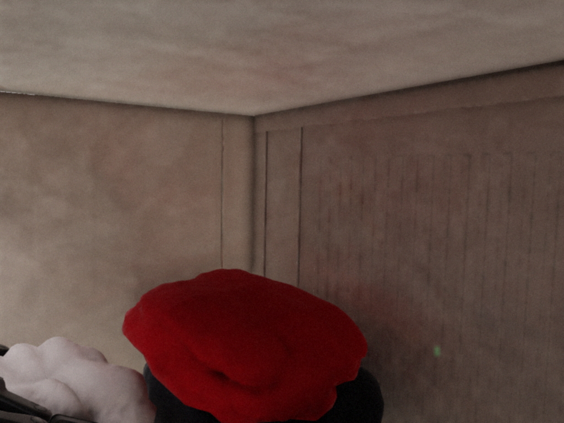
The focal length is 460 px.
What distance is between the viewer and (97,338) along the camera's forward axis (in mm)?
385

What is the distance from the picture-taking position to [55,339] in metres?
0.269

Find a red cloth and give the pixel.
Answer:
(201, 325)

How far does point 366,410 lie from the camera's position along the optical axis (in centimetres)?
25.7

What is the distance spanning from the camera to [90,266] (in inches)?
14.85

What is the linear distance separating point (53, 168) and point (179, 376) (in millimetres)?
214

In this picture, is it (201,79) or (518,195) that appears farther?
(201,79)

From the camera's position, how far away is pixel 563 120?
21.4 centimetres

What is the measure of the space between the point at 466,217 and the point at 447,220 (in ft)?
0.041

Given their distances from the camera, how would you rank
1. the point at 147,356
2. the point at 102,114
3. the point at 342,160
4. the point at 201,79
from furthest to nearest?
the point at 102,114
the point at 342,160
the point at 201,79
the point at 147,356

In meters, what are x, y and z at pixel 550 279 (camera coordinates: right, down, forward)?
(0.128, 0.032, 0.221)

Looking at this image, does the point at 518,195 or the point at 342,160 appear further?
the point at 342,160

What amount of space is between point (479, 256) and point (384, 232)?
70mm

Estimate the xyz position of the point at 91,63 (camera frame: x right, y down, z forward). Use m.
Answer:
(-0.100, -0.077, 0.242)

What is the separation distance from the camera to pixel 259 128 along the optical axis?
439 millimetres

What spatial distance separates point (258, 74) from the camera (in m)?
0.261

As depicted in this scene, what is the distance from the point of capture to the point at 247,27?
0.177m

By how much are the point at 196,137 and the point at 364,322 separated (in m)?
0.218
